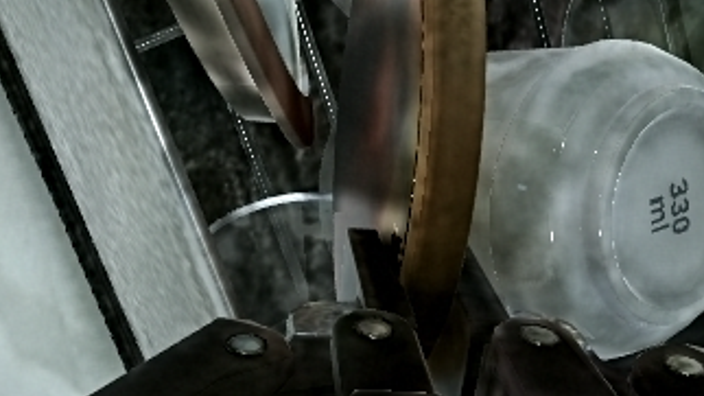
What advance is still needed to bring the fingertips level with the rack at pixel (171, 257)? Tell me briefly.
It's 18 mm.
how much to nudge the hand left or right for the rack at pixel (171, 257)
Tell me briefly.
Something like 45 mm to the left.
